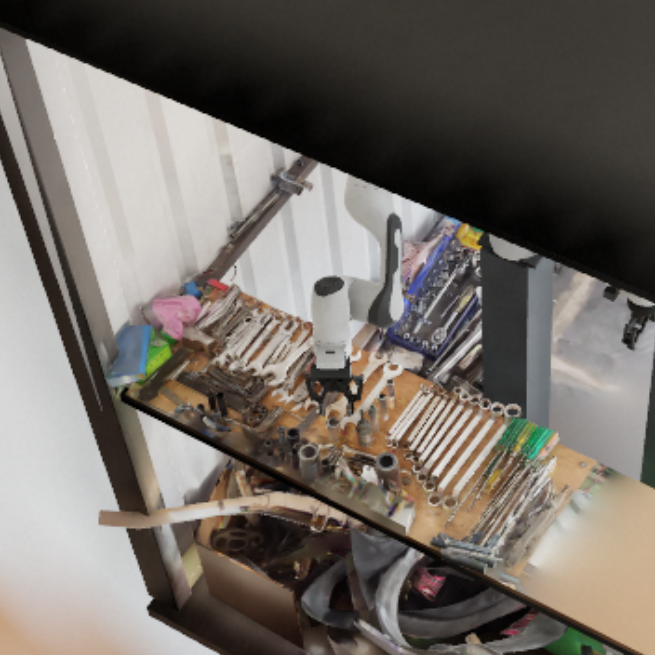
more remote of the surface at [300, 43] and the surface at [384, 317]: the surface at [384, 317]
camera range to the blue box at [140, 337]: 4.27 meters
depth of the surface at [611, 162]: 2.90 meters
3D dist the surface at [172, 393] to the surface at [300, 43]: 1.35 meters
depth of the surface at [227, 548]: 5.03 meters
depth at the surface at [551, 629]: 4.46 meters
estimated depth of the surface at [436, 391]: 4.21 meters
